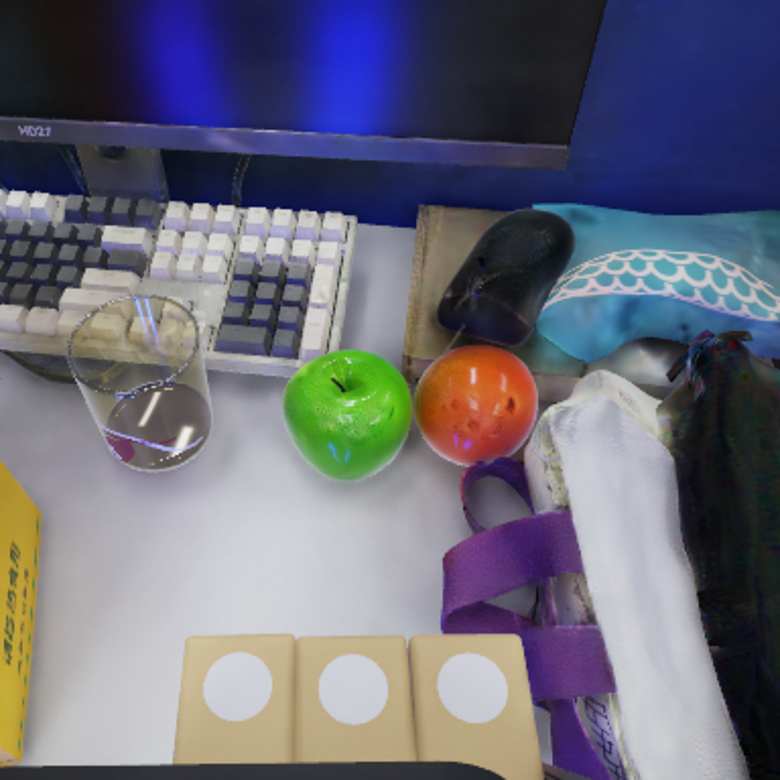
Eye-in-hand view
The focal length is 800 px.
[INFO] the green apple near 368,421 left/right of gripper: right
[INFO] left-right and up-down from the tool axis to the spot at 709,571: right by 192 mm and down by 121 mm
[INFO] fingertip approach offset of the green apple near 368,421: 312 mm
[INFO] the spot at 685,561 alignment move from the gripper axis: right by 183 mm and down by 121 mm
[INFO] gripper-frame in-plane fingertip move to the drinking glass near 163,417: left by 99 mm and down by 81 mm
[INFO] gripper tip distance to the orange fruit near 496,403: 332 mm
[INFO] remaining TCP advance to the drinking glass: 322 mm
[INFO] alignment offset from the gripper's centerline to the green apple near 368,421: right by 23 mm and down by 78 mm
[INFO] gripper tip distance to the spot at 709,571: 322 mm
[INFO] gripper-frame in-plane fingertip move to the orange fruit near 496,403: right by 95 mm and down by 66 mm
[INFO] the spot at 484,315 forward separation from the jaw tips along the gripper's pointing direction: 394 mm
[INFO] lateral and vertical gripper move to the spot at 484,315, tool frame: right by 102 mm and down by 41 mm
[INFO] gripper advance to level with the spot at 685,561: 237 mm
